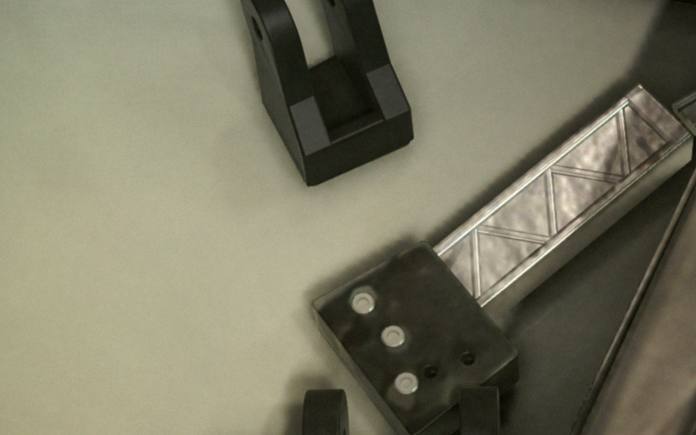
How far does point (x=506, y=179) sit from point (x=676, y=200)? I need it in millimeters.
40
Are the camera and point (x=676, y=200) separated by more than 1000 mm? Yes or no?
no
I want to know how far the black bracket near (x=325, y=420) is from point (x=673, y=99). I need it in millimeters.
125
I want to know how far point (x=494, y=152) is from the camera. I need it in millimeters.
532
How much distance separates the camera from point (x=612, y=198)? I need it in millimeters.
506
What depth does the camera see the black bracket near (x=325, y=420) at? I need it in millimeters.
473
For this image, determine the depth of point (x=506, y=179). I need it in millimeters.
528
